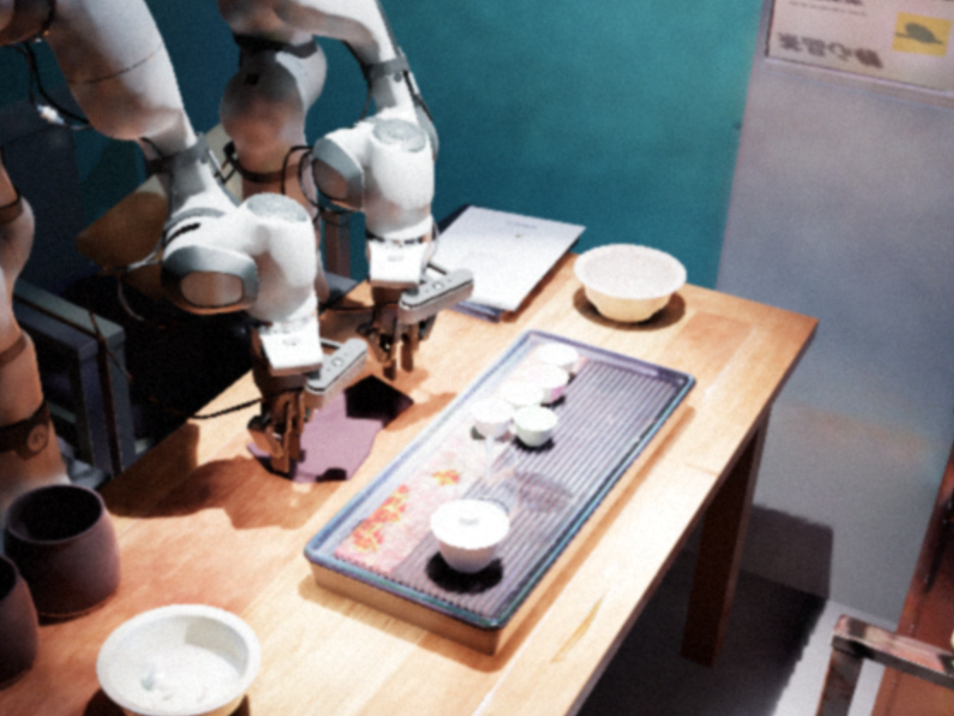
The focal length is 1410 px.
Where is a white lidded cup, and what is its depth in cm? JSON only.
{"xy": [476, 557], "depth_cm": 158.0}
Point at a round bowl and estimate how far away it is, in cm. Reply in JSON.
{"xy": [172, 684], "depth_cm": 152.2}
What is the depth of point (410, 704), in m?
1.51
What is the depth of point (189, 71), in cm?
282.0
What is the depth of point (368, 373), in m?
2.04
